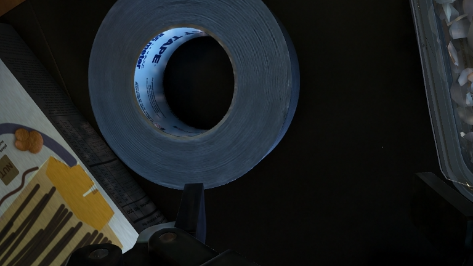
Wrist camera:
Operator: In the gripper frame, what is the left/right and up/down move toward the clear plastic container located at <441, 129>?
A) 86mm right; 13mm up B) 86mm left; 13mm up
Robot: A)
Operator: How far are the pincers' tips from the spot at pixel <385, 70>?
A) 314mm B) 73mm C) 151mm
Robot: C)
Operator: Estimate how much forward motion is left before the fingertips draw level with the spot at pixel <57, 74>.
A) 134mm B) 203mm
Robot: B)
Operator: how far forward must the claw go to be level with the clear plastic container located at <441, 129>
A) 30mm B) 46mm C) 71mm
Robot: B)
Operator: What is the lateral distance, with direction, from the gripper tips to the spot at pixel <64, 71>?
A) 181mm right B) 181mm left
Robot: B)
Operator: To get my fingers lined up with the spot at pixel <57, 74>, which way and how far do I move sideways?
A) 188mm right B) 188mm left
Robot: B)
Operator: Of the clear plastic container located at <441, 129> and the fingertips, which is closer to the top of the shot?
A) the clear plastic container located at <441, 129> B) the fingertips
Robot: A)
